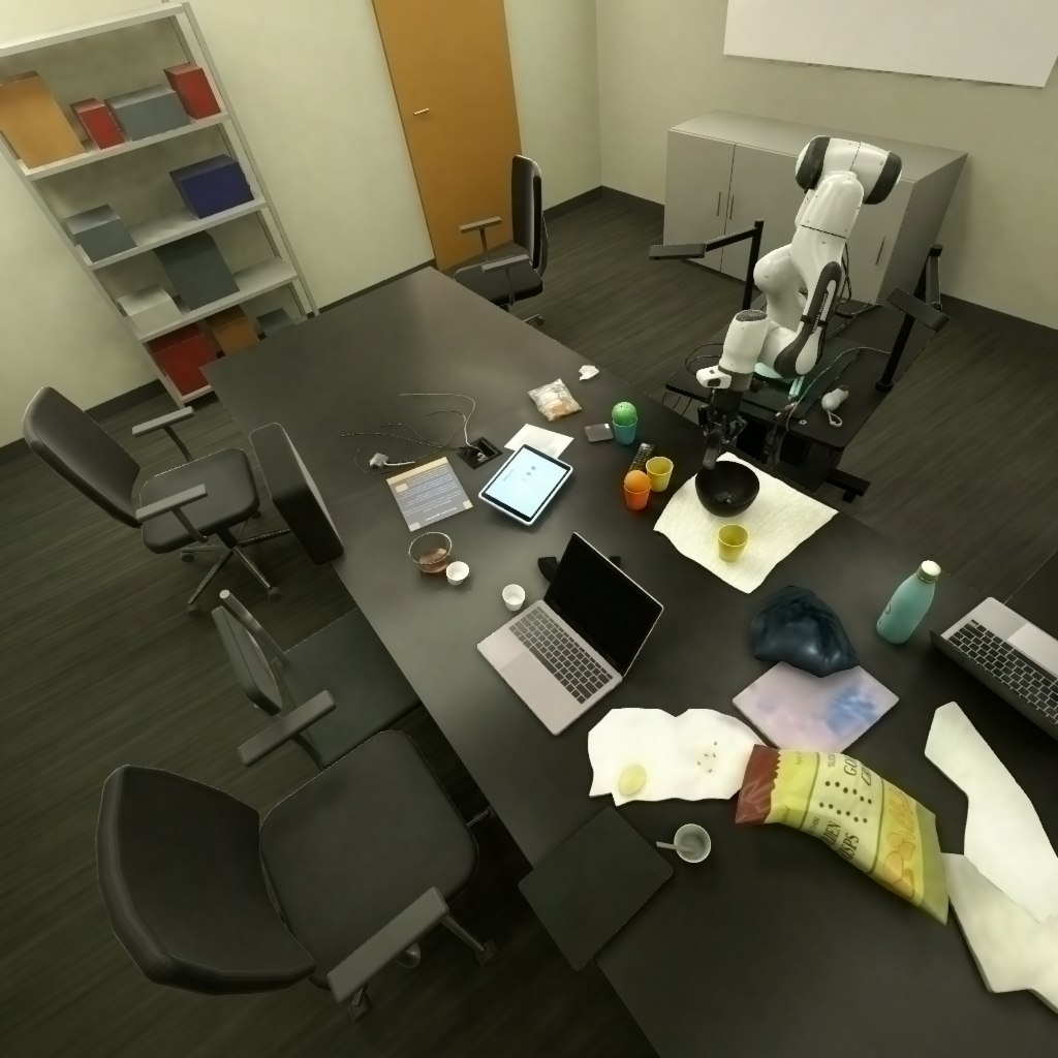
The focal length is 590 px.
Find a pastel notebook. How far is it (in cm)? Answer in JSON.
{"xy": [820, 718], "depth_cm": 127.1}
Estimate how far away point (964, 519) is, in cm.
246.2
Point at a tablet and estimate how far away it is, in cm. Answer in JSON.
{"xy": [539, 472], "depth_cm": 183.2}
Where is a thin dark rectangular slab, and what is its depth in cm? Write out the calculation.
Pixel: (562, 898)
Opposite edges: (546, 929), (640, 835)
Size in pixels = sqrt((640 - 546)^2 + (929 - 835)^2) = 133 px
Physical size ≈ 24.1 cm
Depth = focal length * physical size / size in pixels = 590 * 24.1 / 133 = 106.9 cm
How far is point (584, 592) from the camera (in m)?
1.47
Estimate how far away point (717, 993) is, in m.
1.00
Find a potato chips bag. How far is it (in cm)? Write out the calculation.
Pixel: (843, 791)
Opposite edges: (840, 855), (878, 776)
Size in pixels = sqrt((878 - 840)^2 + (855 - 776)^2) = 88 px
Physical size ≈ 16.2 cm
Depth = focal length * physical size / size in pixels = 590 * 16.2 / 88 = 108.6 cm
